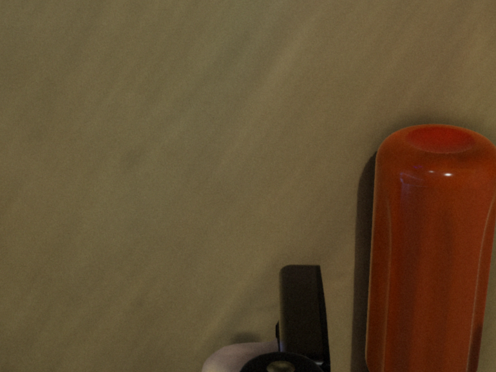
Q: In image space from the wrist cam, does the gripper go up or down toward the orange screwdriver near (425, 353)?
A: Should be down.
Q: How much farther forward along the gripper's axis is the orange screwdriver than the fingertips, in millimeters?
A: Roughly 39 millimeters ahead of the tips.
